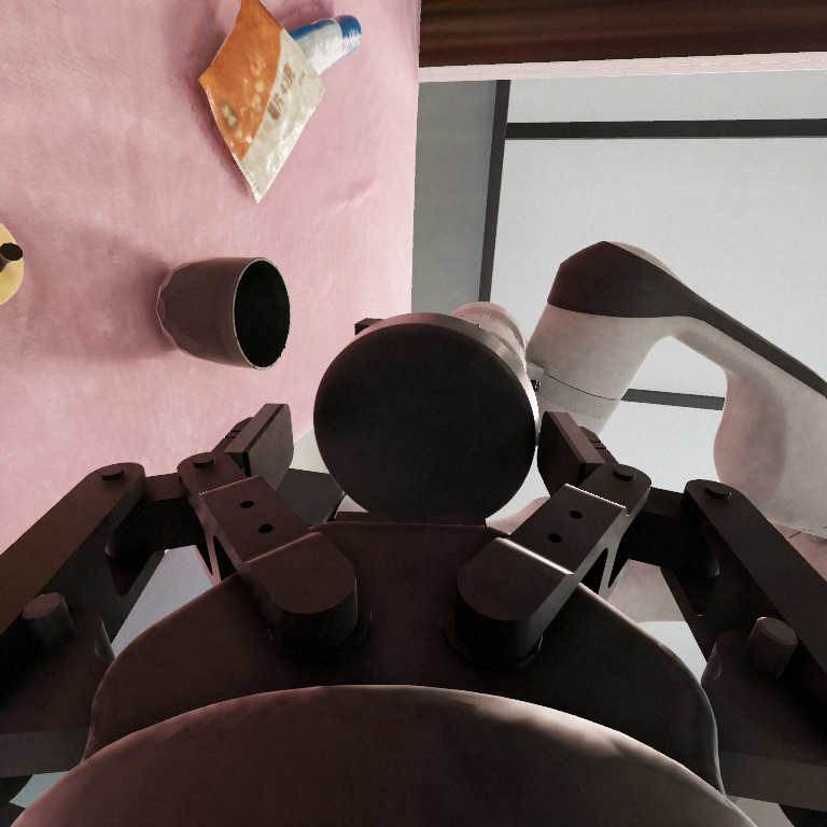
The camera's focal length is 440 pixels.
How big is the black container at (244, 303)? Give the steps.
True size ≈ 9.0 cm
Opposite edges: (156, 310), (290, 314)
Size in pixels = √((290 - 156)² + (314 - 310)²) = 134 px
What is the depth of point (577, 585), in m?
0.075
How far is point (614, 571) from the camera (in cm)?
10.3
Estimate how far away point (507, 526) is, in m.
0.660
